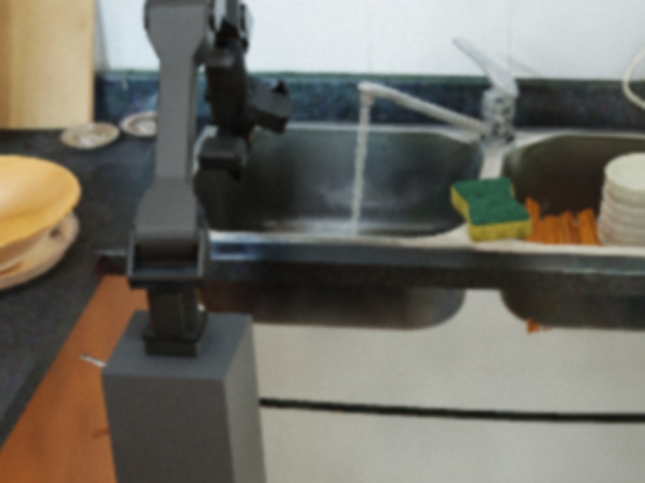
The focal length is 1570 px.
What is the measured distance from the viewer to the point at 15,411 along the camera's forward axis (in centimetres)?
169.4

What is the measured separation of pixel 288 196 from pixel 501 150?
34.0 centimetres

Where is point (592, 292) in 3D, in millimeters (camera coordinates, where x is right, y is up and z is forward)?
(324, -61, 1873)

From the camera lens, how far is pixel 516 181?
221.5cm

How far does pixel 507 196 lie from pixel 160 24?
0.50m

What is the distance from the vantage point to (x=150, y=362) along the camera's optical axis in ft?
5.71

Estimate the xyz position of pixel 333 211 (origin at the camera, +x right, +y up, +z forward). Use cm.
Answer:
(1.6, 4.4, 232.2)

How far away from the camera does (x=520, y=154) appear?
220.7 centimetres

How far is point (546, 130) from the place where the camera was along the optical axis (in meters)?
2.22

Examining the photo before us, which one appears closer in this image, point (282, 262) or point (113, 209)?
point (282, 262)

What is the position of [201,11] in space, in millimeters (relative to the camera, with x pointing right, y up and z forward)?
(-137, 259, 1776)

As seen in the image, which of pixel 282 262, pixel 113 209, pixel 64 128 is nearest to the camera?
pixel 282 262

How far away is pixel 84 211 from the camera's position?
2.08 metres

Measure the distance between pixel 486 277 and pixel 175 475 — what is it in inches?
17.38

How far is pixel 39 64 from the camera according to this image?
7.492 feet

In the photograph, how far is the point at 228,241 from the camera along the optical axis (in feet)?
6.49

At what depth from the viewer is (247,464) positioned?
5.997 ft

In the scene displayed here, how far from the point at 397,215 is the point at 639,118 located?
0.38 m

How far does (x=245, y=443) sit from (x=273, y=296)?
0.28 m

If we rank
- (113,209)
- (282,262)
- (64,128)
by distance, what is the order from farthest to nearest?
(64,128)
(113,209)
(282,262)

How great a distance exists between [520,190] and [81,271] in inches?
25.85
